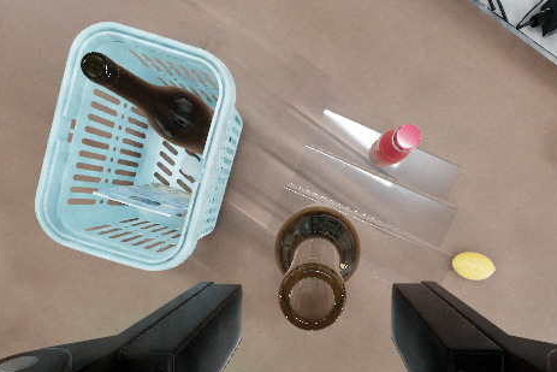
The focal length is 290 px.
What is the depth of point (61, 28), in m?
0.563
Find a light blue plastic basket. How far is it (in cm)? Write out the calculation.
Position in the image: (63, 224)
Edge pixels: (108, 259), (170, 38)
Size in pixels = √((170 − 108)² + (259 − 38)²) = 230 px
Real size ≈ 32.4 cm
Distance = focal length × real size ÷ size in pixels = 290 × 32.4 ÷ 230 = 40.9 cm
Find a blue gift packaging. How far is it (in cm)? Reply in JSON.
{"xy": [143, 199], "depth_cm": 51.0}
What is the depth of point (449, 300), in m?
0.080
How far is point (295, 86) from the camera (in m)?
0.571
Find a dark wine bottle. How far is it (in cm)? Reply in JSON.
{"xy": [165, 108], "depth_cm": 37.6}
